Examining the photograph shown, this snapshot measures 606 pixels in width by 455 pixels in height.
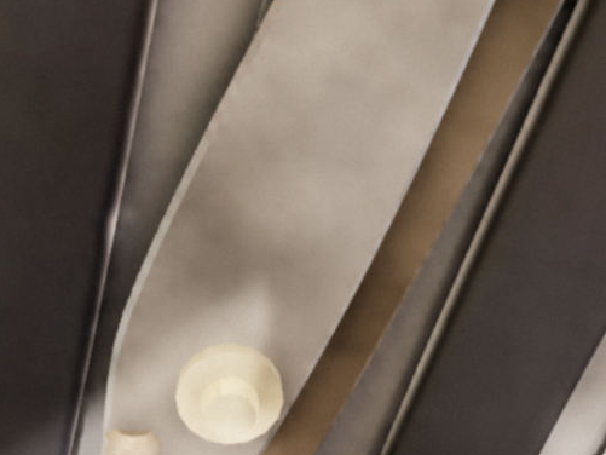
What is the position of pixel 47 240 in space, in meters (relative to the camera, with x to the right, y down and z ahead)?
(-0.037, 0.002, 0.095)

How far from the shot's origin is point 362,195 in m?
0.089

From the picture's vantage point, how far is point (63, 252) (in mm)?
96

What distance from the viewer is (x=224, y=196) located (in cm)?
8.7

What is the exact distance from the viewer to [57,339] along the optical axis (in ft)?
0.329

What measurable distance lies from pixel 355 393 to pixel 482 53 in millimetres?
56

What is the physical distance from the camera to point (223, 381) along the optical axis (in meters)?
0.091

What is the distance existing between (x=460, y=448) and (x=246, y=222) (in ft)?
0.184

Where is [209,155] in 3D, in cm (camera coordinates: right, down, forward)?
(-1.2, -0.9, 8.5)

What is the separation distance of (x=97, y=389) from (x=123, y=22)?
58 mm

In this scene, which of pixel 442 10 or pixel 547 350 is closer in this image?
pixel 442 10

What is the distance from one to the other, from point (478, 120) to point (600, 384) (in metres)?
0.054

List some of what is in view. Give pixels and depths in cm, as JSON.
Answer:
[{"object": "shears", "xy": [338, 259], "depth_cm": 9.2}]

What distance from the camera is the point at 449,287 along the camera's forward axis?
0.357 feet

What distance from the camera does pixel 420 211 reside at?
9.5 cm

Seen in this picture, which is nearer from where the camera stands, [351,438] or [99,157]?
[99,157]

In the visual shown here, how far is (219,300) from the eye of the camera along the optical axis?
0.300ft
